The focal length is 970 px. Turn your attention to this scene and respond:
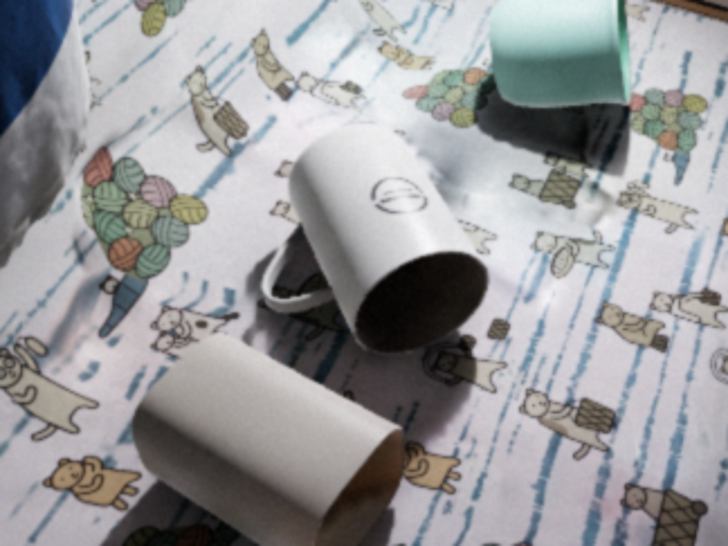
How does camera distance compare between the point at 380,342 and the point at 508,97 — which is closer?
the point at 380,342

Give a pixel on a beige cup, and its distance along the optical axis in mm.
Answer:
(304,497), 425 mm

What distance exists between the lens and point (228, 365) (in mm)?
470

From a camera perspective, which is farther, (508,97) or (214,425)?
(508,97)

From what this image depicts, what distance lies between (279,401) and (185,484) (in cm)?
5.9

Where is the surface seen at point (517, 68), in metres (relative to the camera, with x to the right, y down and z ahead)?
(0.103, -0.138, 0.647)

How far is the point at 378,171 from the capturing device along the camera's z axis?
540 millimetres

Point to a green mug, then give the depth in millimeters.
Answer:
(535,43), 636 millimeters

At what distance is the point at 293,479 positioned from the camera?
1.410 feet

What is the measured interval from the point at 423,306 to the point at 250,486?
175mm

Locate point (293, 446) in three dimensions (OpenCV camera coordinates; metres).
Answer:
(-0.029, 0.075, 0.439)

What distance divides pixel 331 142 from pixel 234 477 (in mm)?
205

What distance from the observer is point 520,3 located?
65.0cm

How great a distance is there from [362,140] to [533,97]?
163 mm

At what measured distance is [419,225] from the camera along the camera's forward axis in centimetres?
51.2

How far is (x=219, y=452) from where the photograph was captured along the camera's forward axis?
0.443 meters

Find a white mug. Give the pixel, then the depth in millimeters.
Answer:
(383, 221), 516 millimeters

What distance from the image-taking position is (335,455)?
1.426 ft

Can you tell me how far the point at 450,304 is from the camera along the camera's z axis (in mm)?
564

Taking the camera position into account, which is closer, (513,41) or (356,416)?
(356,416)
